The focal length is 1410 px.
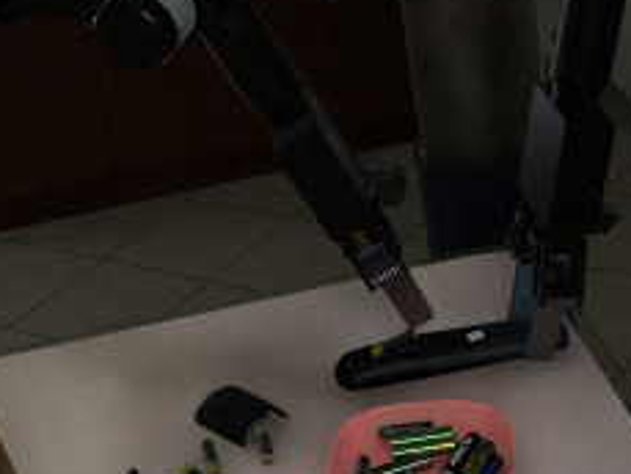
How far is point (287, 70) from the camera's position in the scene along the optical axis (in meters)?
1.08

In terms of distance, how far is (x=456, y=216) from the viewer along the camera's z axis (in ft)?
4.91

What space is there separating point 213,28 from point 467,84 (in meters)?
0.44

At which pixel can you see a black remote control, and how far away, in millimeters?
(502, 334), 1196 millimeters

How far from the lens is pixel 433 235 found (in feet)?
5.05

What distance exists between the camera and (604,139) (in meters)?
1.09

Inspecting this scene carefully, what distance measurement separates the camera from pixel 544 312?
3.812 feet

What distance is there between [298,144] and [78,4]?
0.644 feet

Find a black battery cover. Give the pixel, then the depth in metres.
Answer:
(227, 414), 1.167 metres

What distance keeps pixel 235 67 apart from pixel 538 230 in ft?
0.92

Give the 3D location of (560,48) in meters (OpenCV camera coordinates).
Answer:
(0.187, -0.145, 1.090)

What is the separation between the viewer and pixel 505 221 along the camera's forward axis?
4.873ft

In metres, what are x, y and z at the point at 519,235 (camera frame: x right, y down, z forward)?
(0.171, -0.001, 1.195)

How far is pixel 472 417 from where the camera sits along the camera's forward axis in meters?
1.11

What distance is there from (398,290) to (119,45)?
328mm

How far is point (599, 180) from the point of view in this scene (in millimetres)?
1101

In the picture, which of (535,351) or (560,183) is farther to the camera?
(535,351)
